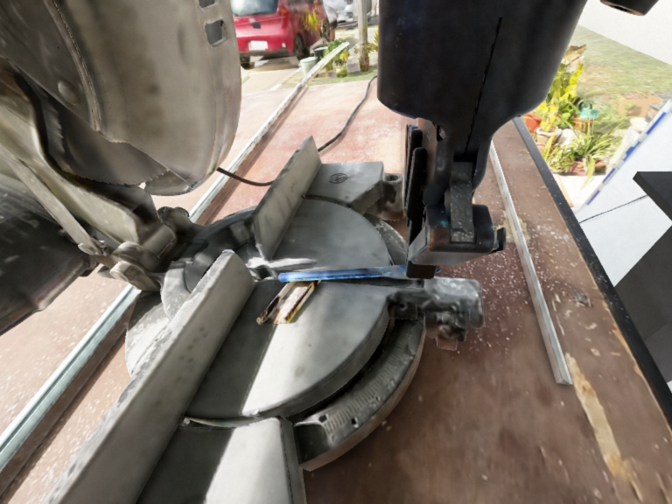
depth check: the thin blue strip at column 392, row 269 vs the long silver metal strip at column 549, row 339, which is farther
A) the thin blue strip
B) the long silver metal strip
-> B
camera to the short metal channel offcut at column 300, row 290 distance pls
A) 249mm
B) 428mm
-> A
Does the camera see the spot at column 555, row 325 from a shorter distance than the spot at column 476, row 200?
A) No
B) Yes
-> B
Could you estimate how far the spot at column 382, row 147 is from the camera?
A) 406mm
B) 610mm
-> B
